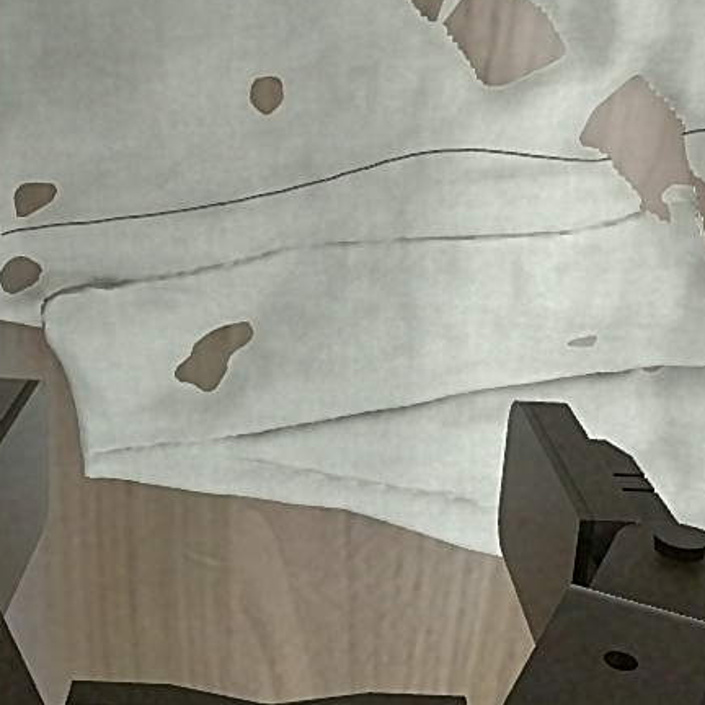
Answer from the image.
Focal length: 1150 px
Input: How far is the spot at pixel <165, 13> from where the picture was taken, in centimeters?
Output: 24.5
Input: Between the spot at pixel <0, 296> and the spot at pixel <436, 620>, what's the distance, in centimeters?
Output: 14.2
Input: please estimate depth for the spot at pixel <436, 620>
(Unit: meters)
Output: 0.310
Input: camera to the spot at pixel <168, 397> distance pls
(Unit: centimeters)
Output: 28.3
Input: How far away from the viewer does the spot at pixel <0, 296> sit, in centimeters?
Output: 27.2
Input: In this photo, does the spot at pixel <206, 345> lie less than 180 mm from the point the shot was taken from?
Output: No
